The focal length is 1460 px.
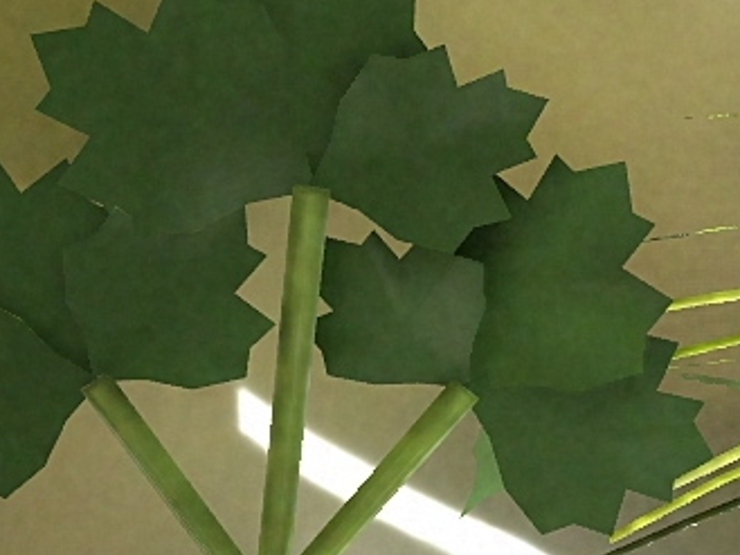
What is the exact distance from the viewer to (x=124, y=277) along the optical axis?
0.274 ft

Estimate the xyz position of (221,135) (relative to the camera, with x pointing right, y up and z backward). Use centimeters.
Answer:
(-0.8, 0.8, -8.0)

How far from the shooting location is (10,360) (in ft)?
0.281

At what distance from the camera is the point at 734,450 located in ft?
0.494

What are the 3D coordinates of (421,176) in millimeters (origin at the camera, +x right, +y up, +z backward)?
(3, 6, -81)

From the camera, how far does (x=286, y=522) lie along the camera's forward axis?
0.092 m

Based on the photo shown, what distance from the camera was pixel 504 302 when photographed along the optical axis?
8.9 centimetres

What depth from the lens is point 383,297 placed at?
3.40 inches

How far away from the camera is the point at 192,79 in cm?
7.9

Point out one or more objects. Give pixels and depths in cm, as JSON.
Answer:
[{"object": "coriander sprig", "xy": [390, 120], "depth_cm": 8.0}]

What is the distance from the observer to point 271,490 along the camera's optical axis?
91 mm
